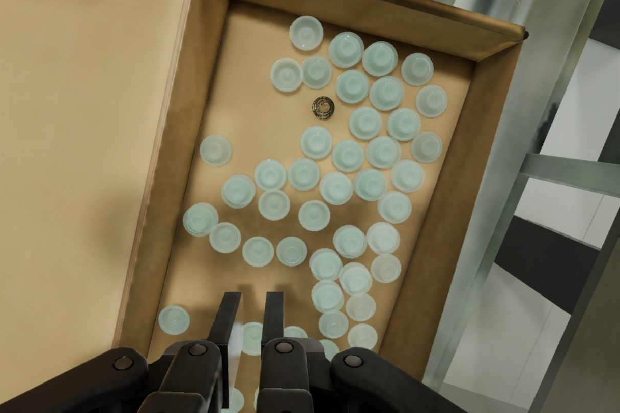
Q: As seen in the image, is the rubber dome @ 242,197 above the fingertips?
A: Yes.
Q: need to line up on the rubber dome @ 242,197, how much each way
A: 0.6 centimeters to the left and 4.5 centimeters up.
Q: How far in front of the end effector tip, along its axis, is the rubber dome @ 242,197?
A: 1.3 centimeters.
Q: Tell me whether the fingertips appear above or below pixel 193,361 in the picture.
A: Above.
